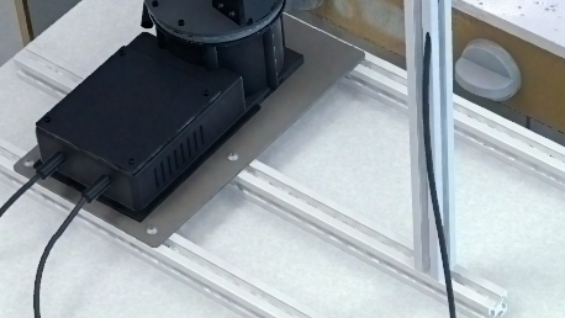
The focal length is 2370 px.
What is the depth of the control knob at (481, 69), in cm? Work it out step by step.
Physical size ≈ 5.3 cm
Edges: (461, 56), (515, 92)
Apparent size = sqrt((515 - 461)^2 + (92 - 56)^2) = 65 px
Depth = focal length * physical size / apparent size = 2370 * 5.3 / 65 = 193.2 cm
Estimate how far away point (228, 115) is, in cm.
162.0
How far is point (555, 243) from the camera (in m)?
1.578
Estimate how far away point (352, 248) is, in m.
1.578
